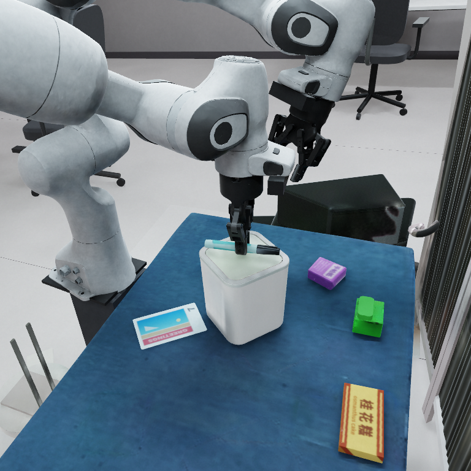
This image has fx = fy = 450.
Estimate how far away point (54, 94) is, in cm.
45.5
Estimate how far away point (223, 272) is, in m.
0.830
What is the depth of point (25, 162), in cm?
84.2
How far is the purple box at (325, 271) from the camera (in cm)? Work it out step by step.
Actual size ≈ 7.0 cm
Edges: (312, 264), (340, 280)
Size in the image = sqrt((340 - 312)^2 + (280 - 264)^2) = 32 px
Distance from the camera = focal length * actual size / size in the image = 450 * 7.0 / 32 = 98.4 cm
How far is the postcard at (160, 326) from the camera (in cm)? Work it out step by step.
Actual size ≈ 14.1 cm
Edges: (136, 334), (200, 315)
Size in the image = sqrt((200 - 136)^2 + (334 - 315)^2) = 67 px
Distance from the camera = focal length * actual size / size in the image = 450 * 14.1 / 67 = 94.7 cm
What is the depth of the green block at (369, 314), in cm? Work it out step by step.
Actual size ≈ 7.4 cm
Edges: (366, 334), (372, 297)
Size in the image = sqrt((372 - 366)^2 + (334 - 297)^2) = 37 px
Distance from the camera = focal length * actual size / size in the image = 450 * 7.4 / 37 = 90.0 cm
